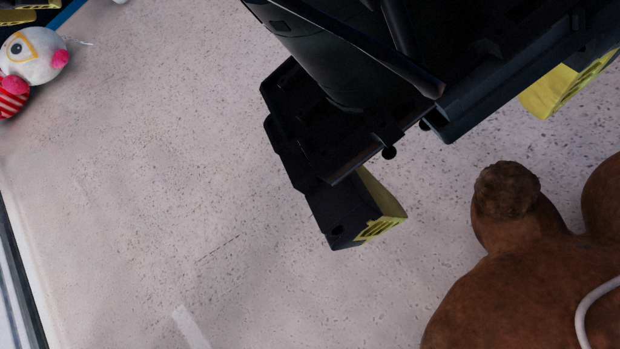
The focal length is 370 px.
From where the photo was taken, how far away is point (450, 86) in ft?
0.359

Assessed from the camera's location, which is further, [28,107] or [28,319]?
[28,107]

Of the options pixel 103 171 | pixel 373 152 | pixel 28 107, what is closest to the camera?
pixel 373 152

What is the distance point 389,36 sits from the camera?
0.298 ft

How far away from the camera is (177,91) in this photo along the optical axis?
53.0 centimetres

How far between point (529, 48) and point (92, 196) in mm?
528

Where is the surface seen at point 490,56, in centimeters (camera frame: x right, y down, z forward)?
(5.3, -3.4, 10.8)

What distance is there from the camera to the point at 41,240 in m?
0.490

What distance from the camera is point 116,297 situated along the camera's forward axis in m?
0.399

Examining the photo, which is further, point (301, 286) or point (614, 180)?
point (301, 286)

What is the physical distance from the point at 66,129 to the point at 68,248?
0.753 feet

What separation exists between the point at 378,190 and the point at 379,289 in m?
0.152

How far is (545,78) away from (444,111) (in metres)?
0.071

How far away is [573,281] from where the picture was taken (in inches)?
7.33

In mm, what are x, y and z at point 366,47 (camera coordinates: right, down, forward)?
(9, -21, 61)

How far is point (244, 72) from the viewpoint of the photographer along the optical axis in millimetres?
493

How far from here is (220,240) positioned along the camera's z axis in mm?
382

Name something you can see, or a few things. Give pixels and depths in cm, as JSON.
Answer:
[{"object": "plush toy", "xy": [20, 68], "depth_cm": 62.8}]
